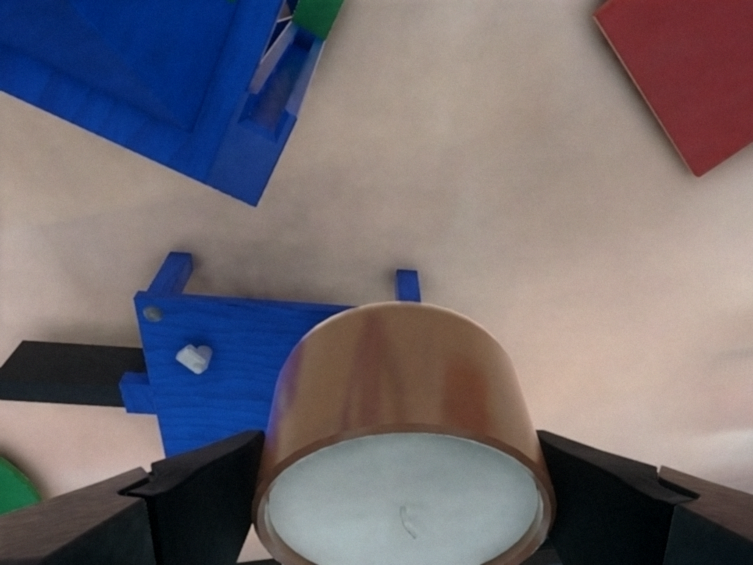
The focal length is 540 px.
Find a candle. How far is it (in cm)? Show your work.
Pixel: (406, 452)
Opposite edges: (266, 433), (536, 433)
Size in pixels = 536 - 266 = 270 px
Physical size ~ 5.2 cm
Depth = focal length * physical size / size in pixels = 540 * 5.2 / 270 = 10.4 cm
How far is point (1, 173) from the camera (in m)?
0.159
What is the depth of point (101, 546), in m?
0.063
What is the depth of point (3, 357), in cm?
20.0
